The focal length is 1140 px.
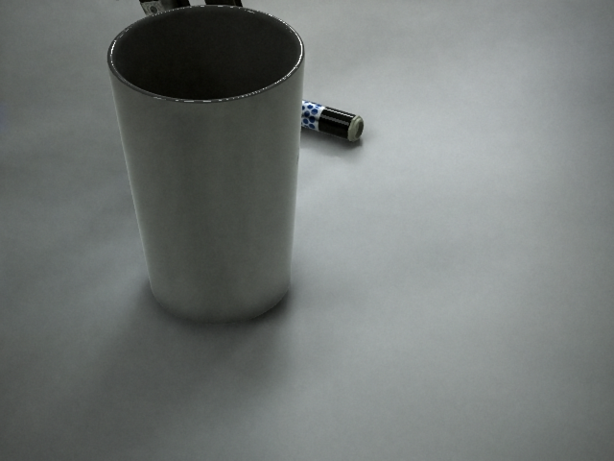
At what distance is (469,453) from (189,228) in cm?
15.4

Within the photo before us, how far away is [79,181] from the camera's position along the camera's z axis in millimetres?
628

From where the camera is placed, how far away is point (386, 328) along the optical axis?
0.54 m

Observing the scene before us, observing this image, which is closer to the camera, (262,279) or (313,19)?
(262,279)

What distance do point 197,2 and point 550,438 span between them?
43.7 centimetres

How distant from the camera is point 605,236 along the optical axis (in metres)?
0.59

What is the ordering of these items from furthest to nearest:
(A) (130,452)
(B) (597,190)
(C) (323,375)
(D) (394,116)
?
(D) (394,116) > (B) (597,190) > (C) (323,375) > (A) (130,452)

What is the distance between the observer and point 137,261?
22.60 inches

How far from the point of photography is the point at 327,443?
1.577ft

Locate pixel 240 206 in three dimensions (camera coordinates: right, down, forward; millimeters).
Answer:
(-29, -10, 491)

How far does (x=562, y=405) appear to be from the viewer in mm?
498

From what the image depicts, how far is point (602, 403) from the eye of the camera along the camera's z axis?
0.50 meters

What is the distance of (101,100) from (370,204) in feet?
0.63

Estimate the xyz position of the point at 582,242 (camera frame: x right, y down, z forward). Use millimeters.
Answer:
(142, 6, 586)

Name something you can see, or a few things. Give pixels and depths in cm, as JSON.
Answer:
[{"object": "white mug", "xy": [200, 204], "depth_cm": 48.7}]

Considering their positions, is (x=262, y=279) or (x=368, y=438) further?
(x=262, y=279)

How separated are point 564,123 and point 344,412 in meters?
0.27

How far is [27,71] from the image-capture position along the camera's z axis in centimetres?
72.0
